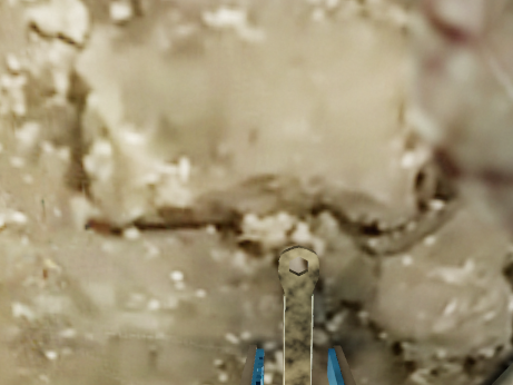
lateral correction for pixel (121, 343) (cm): left by 9.1
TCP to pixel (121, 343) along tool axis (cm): 0.5
